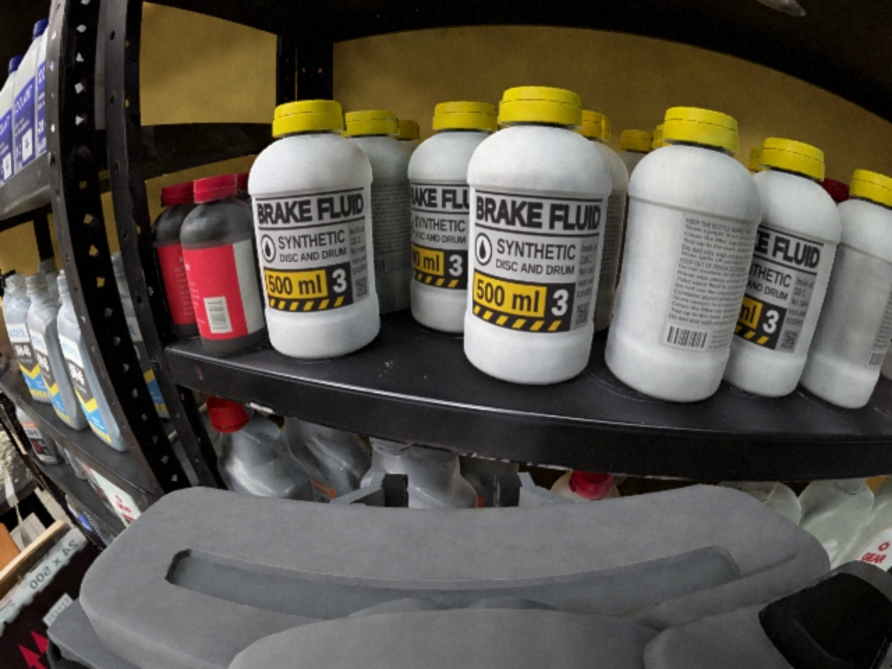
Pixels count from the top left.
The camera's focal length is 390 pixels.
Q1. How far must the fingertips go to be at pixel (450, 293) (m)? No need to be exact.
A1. 0.13 m

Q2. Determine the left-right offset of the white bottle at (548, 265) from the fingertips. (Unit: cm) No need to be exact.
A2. right: 5 cm

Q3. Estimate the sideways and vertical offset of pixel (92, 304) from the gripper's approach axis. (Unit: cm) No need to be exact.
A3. left: 27 cm, up: 9 cm

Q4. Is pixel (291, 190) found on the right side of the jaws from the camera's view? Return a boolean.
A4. false

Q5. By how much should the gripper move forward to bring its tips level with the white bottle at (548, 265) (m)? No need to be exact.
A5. 0.02 m

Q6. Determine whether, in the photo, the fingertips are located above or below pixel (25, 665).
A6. above

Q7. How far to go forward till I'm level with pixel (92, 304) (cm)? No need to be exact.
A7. 5 cm

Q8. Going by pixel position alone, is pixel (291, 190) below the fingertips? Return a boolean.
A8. false

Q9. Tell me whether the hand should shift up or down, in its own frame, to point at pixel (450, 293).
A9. up

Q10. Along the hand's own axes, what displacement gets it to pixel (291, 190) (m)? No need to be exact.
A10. left: 0.08 m, up: 0.14 m, forward: 0.03 m

